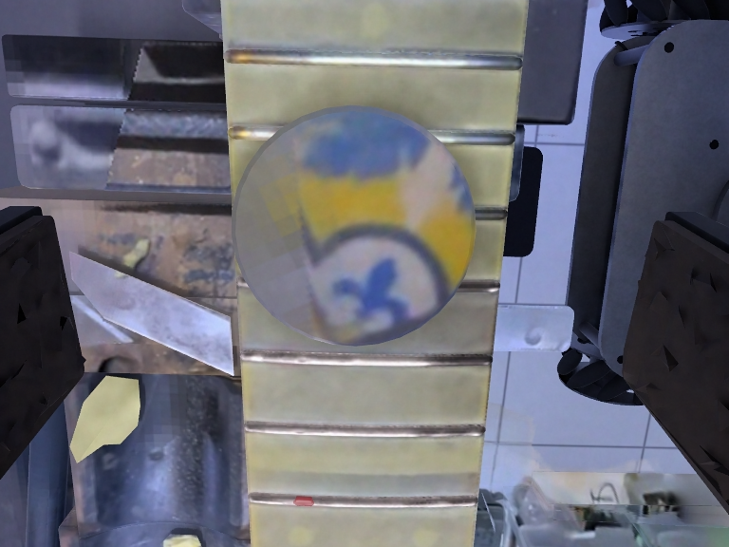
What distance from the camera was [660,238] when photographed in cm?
7.5

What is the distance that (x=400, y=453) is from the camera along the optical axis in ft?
0.420

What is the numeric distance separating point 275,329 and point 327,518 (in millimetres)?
48

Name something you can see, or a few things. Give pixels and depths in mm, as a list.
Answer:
- silver blade [146,304]: 174 mm
- metal strip [519,331]: 182 mm

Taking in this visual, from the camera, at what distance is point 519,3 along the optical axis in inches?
4.11

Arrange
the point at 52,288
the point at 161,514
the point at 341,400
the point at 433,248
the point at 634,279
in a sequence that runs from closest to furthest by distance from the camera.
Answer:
the point at 52,288
the point at 433,248
the point at 341,400
the point at 161,514
the point at 634,279

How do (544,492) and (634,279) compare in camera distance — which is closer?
(634,279)

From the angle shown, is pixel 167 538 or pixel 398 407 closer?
pixel 398 407

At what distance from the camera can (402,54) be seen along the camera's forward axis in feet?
0.344

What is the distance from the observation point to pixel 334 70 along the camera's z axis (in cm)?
10.6

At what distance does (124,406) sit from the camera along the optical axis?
193 millimetres

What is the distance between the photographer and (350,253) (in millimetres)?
103

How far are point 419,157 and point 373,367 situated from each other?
0.047 meters

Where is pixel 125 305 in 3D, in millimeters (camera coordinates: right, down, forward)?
(-73, 10, 174)

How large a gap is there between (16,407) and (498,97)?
92 millimetres

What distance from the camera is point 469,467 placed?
0.427ft

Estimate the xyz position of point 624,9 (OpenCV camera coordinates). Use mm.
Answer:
(387, -392, 854)

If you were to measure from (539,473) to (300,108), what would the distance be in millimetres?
1240
